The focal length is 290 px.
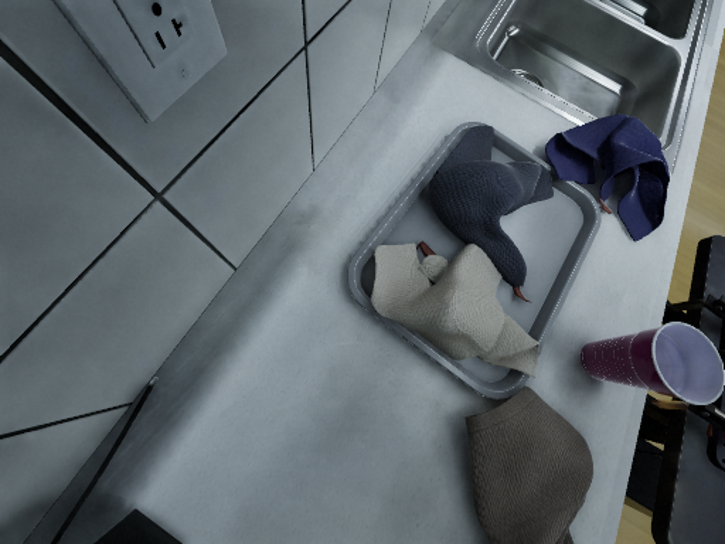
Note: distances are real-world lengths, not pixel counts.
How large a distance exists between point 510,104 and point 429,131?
19.3 cm

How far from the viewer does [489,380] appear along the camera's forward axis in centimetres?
41.3

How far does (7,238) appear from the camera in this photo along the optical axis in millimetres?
148

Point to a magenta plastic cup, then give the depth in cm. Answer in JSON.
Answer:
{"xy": [674, 367], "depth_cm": 37.5}

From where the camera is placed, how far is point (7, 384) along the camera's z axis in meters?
0.191

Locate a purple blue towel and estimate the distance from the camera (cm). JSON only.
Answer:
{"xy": [567, 149], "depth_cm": 55.0}

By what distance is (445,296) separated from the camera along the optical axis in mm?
365

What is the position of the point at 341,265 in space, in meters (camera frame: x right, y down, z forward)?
(-0.031, -0.010, 0.436)

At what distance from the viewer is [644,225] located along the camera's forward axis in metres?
0.526

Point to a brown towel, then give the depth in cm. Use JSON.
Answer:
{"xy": [554, 476], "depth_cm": 36.6}

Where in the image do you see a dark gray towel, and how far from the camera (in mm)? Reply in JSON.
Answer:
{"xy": [487, 193], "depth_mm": 426}

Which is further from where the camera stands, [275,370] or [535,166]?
[535,166]

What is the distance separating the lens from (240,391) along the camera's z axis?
1.218ft

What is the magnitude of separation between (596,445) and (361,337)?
369mm

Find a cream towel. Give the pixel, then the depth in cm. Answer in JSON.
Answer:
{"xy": [400, 276], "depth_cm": 42.3}

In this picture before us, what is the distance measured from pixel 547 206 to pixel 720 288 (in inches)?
15.95

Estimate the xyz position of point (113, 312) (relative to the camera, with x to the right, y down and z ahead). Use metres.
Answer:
(-0.210, 0.034, 0.242)

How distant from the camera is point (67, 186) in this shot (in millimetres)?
159

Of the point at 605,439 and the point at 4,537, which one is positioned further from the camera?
the point at 605,439

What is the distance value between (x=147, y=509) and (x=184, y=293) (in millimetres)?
250

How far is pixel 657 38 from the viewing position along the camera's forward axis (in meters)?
0.704

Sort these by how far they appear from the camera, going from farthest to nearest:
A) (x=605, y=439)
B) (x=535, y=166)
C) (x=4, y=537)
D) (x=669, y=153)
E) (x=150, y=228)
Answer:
(x=669, y=153) > (x=535, y=166) > (x=605, y=439) > (x=4, y=537) > (x=150, y=228)
